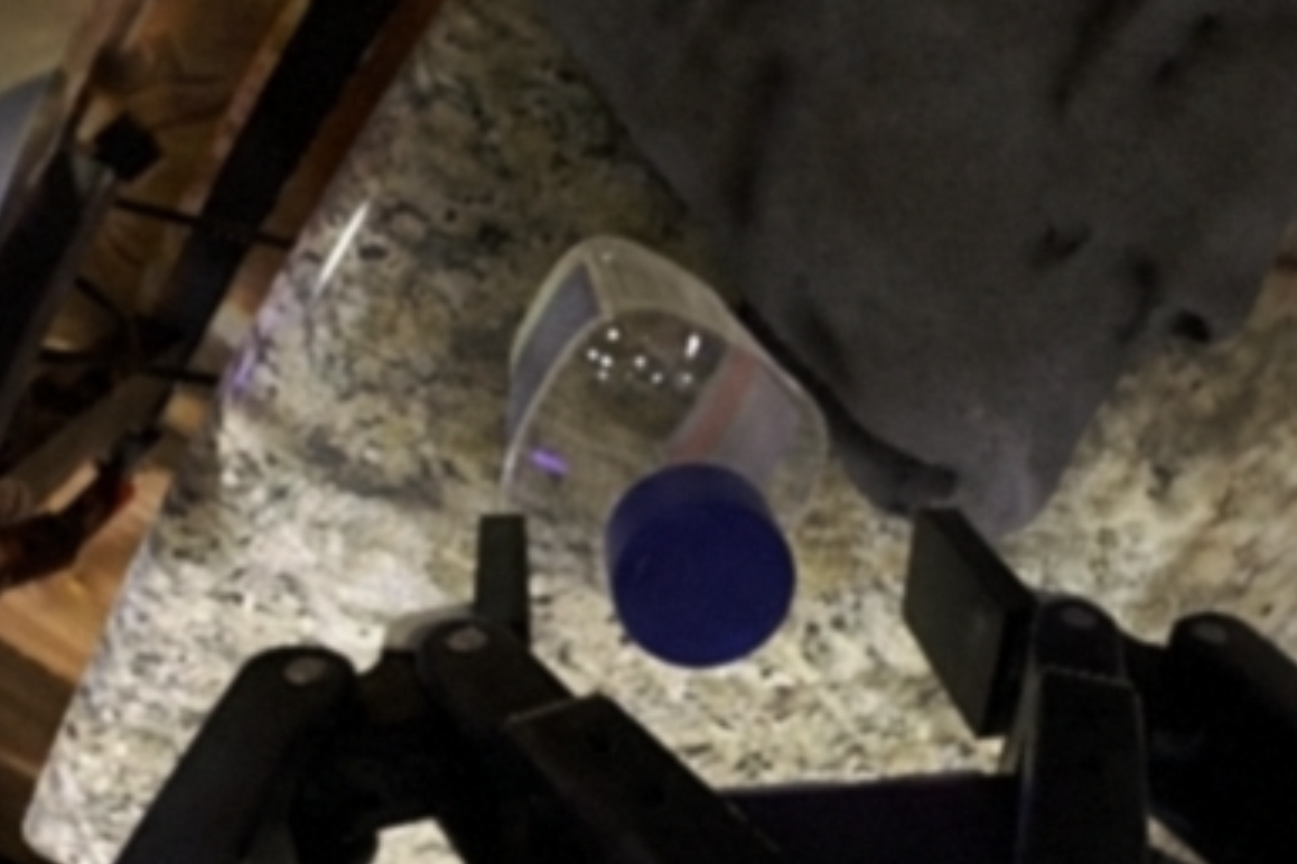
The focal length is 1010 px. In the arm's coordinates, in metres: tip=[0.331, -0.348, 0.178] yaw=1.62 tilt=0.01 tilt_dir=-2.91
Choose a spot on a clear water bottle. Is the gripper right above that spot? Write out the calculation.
Clear water bottle: pixel (646, 327)
Where the gripper would land: (629, 331)
Error right in the picture ≈ -0.009 m
Error up in the picture ≈ 0.028 m
Picture right, in the arm's axes = (cos(yaw), sin(yaw)) = (cos(1.62), sin(1.62)) = (-0.049, 0.999)
Picture up, in the arm's axes = (-sin(yaw), cos(yaw)) = (-0.999, -0.049)
Move = error right * picture right + error up * picture up = -0.009 * (-0.049, 0.999) + 0.028 * (-0.999, -0.049) = (-0.028, -0.010) m
Goal = tip + move = (0.331, -0.348) + (-0.028, -0.010) = (0.303, -0.358) m
Length of the move = sqrt((-0.028)^2 + (-0.010)^2) = 0.030 m
Lined up (within 0.02 m)? 0.030 >= 0.02, so no
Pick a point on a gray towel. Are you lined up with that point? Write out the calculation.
Gray towel: pixel (838, 31)
Where the gripper would land: (629, 331)
Error right in the picture ≈ 0.052 m
Error up in the picture ≈ 0.095 m
Picture right, in the arm's axes = (cos(yaw), sin(yaw)) = (cos(1.62), sin(1.62)) = (-0.049, 0.999)
Picture up, in the arm's axes = (-sin(yaw), cos(yaw)) = (-0.999, -0.049)
Move = error right * picture right + error up * picture up = 0.052 * (-0.049, 0.999) + 0.095 * (-0.999, -0.049) = (-0.097, 0.047) m
Goal = tip + move = (0.331, -0.348) + (-0.097, 0.047) = (0.234, -0.301) m
Length of the move = sqrt((-0.097)^2 + 0.047^2) = 0.108 m
Lined up (within 0.02 m)? 0.108 >= 0.02, so no
